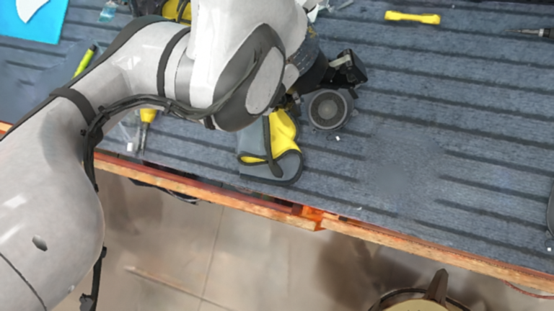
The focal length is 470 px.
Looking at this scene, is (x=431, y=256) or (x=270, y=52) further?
(x=431, y=256)

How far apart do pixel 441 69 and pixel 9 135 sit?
0.558m

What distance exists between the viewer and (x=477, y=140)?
658 mm

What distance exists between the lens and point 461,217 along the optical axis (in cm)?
65.7

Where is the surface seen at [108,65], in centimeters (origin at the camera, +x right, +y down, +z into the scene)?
(-16.9, -9.1, 47.1)

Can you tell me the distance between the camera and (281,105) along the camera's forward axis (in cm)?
70.4

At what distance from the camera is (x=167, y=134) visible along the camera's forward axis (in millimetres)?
851

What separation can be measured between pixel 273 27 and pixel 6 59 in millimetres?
811

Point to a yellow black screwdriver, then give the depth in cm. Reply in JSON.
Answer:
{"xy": [146, 121], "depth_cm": 83.8}

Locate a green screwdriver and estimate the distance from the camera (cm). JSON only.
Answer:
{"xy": [87, 57], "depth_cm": 92.4}

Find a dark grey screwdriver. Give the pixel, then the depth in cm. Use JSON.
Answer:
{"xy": [550, 31], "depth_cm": 62.2}

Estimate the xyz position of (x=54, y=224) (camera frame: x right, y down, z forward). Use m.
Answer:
(-0.148, 0.046, 0.312)

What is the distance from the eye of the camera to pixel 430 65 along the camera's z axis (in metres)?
0.691

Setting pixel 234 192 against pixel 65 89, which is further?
pixel 234 192

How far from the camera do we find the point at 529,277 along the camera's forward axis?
623mm

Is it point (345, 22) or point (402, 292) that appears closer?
point (345, 22)

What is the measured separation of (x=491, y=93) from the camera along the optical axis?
0.657 m

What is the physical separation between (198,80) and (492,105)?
431 mm

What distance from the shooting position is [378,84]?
0.717m

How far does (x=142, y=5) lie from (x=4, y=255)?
26.96 inches
